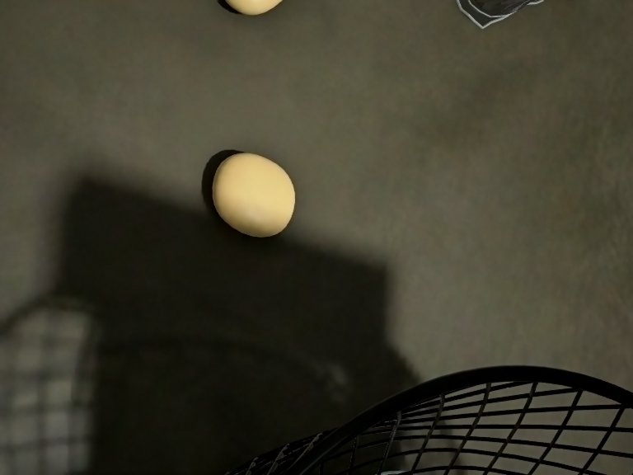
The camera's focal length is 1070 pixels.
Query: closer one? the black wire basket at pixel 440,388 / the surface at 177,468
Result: the black wire basket at pixel 440,388
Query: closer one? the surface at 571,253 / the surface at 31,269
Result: the surface at 31,269
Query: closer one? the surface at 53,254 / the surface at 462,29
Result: the surface at 53,254
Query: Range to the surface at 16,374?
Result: approx. 273 mm
